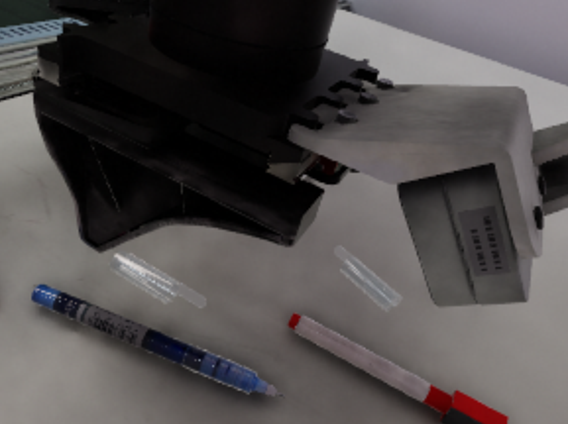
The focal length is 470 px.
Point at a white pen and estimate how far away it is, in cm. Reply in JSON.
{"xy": [411, 381], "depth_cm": 21.6}
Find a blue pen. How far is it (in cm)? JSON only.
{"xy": [93, 318], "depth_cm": 21.2}
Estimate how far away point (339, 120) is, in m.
0.127
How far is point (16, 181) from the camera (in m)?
0.293
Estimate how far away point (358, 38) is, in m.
0.725
